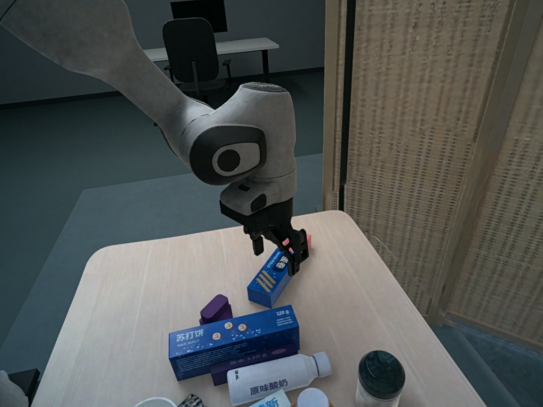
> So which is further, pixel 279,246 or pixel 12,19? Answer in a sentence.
Comparing pixel 12,19 and pixel 279,246, the more distant object is pixel 279,246.
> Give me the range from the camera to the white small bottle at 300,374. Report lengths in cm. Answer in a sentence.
Along the camera's viewing axis, the white small bottle at 300,374 is 52.7 cm out.
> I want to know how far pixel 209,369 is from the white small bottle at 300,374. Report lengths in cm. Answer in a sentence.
The distance of pixel 209,369 from the white small bottle at 300,374 is about 15.7 cm.
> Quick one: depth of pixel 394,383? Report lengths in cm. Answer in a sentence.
Pixel 394,383 is at a depth of 45.1 cm.
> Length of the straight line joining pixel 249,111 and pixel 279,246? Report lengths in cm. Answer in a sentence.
Going straight from pixel 249,111 to pixel 279,246 covers 25.0 cm.
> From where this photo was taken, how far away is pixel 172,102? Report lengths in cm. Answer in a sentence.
Measured from the camera, pixel 172,102 is 51.6 cm away.
